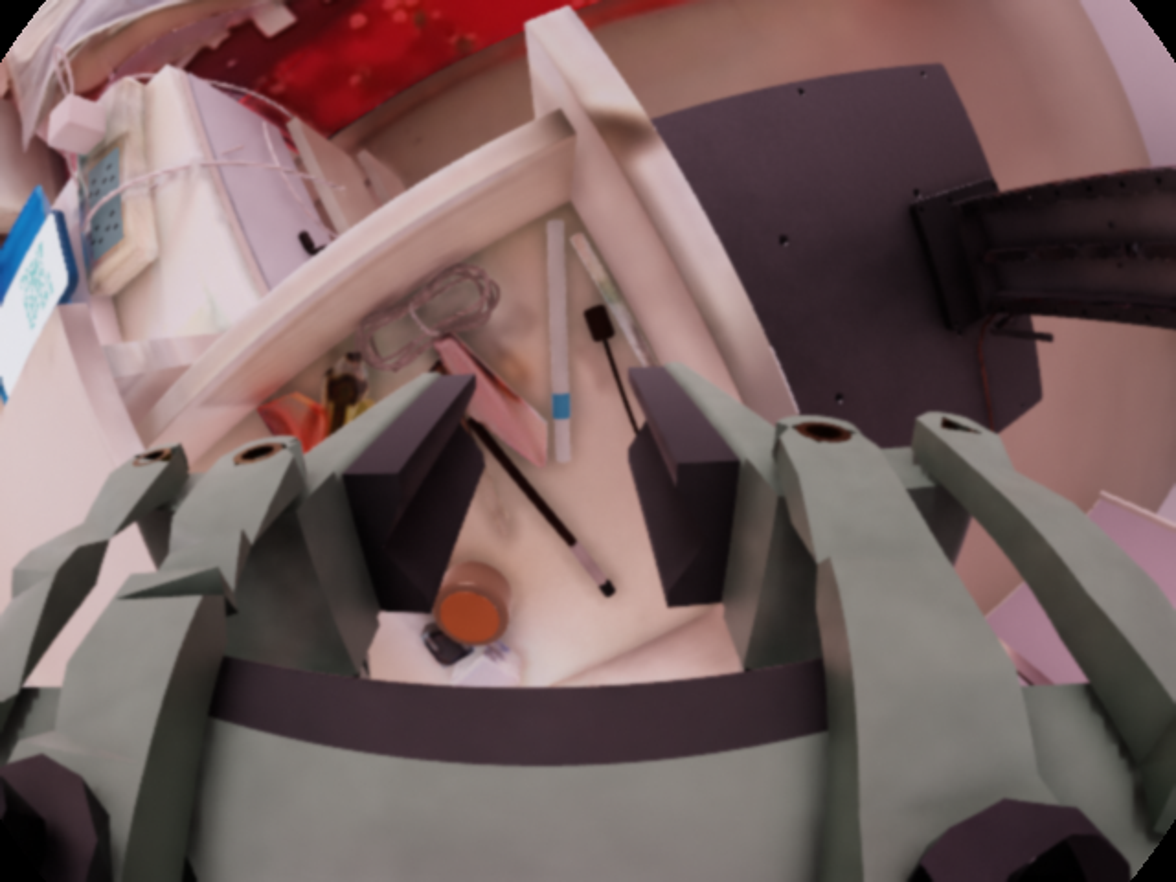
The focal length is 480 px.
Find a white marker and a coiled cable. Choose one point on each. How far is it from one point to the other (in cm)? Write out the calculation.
White marker: at (557, 307), depth ≈ 23.0 cm
Coiled cable: at (373, 357), depth ≈ 22.7 cm
Offset across the image ≈ 9.7 cm
Depth offset = 23.0 - 22.7 = 0.3 cm
Distance = √(offset across the image² + depth offset²) = √(9.7² + 0.3²) = 9.7 cm
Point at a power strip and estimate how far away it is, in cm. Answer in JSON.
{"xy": [124, 160], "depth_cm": 17.3}
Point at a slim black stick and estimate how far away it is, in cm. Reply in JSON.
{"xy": [497, 454], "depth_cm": 24.8}
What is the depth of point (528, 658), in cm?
28.7
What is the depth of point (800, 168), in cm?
43.3
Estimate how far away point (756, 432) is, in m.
0.06
